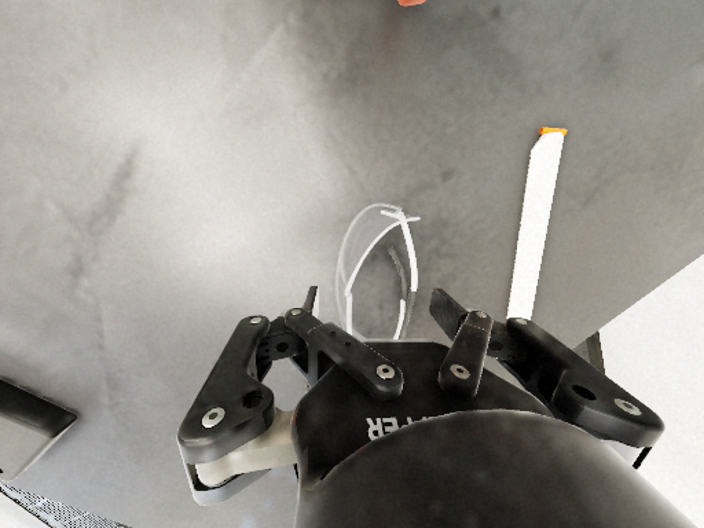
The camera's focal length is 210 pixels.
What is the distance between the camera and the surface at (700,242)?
~20.5 cm
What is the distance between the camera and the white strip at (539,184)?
~17.9 cm
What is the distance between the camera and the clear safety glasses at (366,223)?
~15.8 cm
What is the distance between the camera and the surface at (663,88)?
~16.6 cm
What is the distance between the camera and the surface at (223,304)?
~20.6 cm
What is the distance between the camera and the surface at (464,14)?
~14.9 cm
